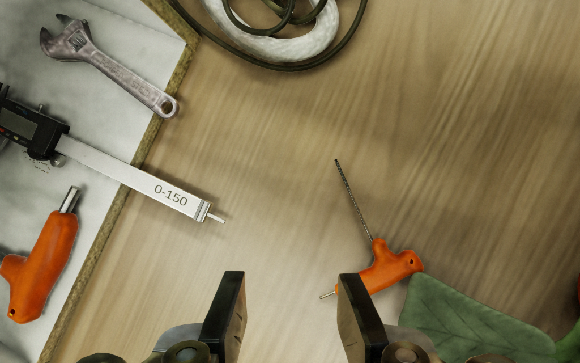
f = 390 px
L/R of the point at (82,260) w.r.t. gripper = left
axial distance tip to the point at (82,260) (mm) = 157
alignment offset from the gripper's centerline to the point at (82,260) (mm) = left by 167; down by 77
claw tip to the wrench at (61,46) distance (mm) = 310
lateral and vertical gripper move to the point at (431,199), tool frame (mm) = right by 99; down by 16
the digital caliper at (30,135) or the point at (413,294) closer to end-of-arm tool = point at (413,294)
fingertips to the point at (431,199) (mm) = 168
